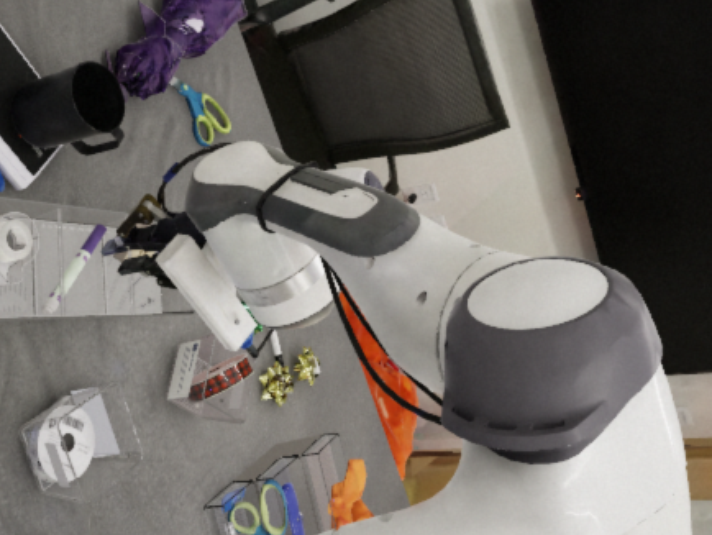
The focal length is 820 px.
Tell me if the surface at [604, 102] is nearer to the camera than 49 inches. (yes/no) No.
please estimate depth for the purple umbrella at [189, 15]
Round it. About 47 inches.
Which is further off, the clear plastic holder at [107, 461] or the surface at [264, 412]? The surface at [264, 412] is further.
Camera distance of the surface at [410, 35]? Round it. Maybe 78 inches.
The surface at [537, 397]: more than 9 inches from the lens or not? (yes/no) Yes.
